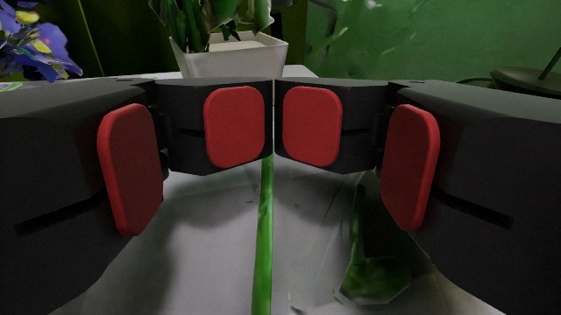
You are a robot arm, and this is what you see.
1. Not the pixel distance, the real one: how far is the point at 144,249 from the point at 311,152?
~9.2 centimetres
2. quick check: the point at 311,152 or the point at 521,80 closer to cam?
the point at 311,152
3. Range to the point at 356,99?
~10.8 centimetres
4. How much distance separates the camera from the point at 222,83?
~11.1 centimetres
